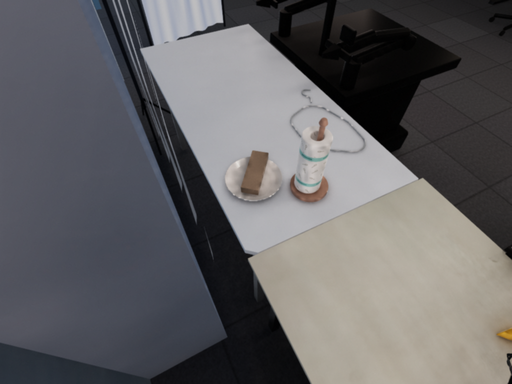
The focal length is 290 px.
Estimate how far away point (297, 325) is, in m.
0.741
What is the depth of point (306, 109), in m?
1.268
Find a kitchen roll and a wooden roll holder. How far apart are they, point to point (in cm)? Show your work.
Kitchen roll: at (312, 154), depth ~ 81.3 cm
Wooden roll holder: at (321, 194), depth ~ 96.2 cm
Offset in the image plane ~ 12.9 cm
Depth offset = 96.2 - 81.3 = 14.9 cm
Distance = sqrt(offset in the image plane**2 + depth offset**2) = sqrt(12.9**2 + 14.9**2) = 19.7 cm
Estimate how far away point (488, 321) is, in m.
0.745
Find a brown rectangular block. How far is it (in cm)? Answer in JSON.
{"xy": [259, 158], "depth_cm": 101.9}
